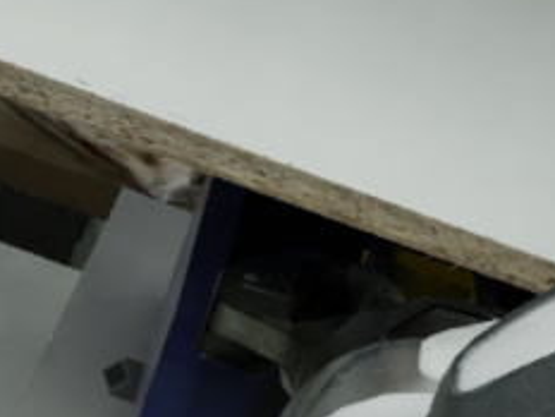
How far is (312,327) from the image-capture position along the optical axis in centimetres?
113.4

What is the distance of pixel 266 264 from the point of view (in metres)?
1.164

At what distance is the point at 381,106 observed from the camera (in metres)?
1.108

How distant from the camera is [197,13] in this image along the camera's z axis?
3.670ft

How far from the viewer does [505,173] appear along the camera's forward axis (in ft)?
3.608

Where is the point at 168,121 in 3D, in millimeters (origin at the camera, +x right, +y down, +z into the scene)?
(-30, -24, 1075)

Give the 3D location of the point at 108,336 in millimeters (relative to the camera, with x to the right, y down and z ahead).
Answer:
(-59, 45, 1354)

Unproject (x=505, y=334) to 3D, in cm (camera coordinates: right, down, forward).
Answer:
(5.8, 3.2, 96.6)

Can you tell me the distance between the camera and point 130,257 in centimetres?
139.1

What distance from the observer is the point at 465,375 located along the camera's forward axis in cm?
95.7

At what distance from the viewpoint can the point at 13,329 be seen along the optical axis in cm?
145.4

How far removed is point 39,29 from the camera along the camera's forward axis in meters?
1.091
